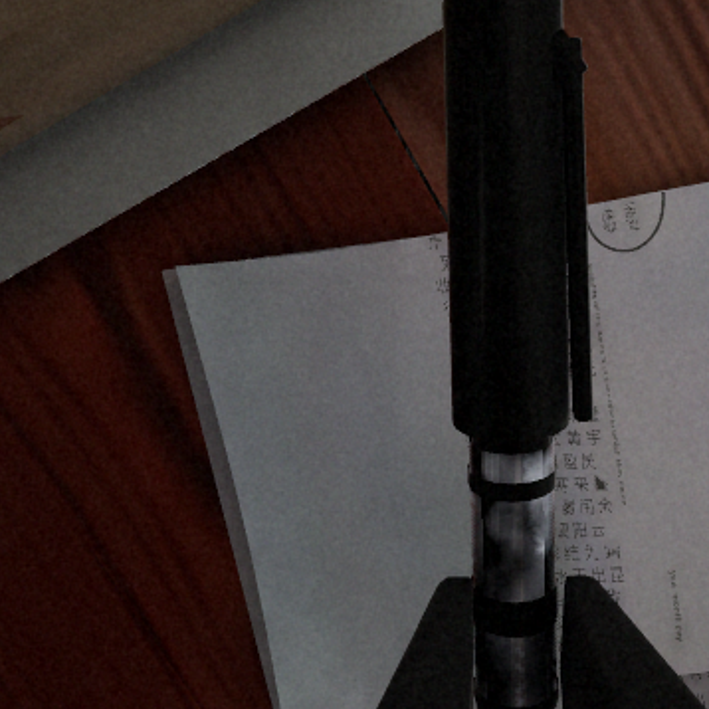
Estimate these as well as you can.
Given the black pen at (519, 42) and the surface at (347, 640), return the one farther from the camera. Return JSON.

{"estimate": "surface at (347, 640)"}

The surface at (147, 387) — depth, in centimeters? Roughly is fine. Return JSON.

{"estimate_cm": 27}

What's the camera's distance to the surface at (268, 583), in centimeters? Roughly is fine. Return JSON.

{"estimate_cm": 27}

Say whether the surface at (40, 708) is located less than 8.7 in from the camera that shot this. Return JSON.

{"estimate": false}

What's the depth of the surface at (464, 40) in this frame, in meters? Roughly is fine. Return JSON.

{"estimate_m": 0.08}

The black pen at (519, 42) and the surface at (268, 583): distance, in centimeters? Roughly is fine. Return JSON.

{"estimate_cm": 22}

